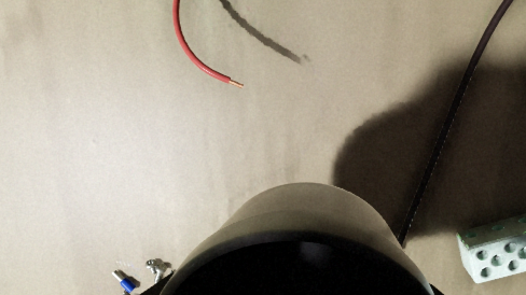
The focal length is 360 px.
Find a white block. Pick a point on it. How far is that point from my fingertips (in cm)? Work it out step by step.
Where the fingertips would meet: pixel (299, 293), depth ≈ 10.9 cm
White block: pixel (506, 247), depth ≈ 17.6 cm
Forward = object depth - fingertip depth = 17.6 - 10.9 = 6.7 cm
Right of the fingertips ≈ 9.9 cm
Down from the fingertips ≈ -0.4 cm
Straight-line distance = sqrt(forward^2 + right^2 + down^2) = sqrt(6.7^2 + 9.9^2 + (-0.4)^2) = 12.0 cm
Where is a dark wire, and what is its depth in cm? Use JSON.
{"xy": [428, 169], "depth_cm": 17.4}
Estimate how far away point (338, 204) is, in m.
0.100
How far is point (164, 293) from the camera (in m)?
0.082
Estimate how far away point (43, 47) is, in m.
0.171
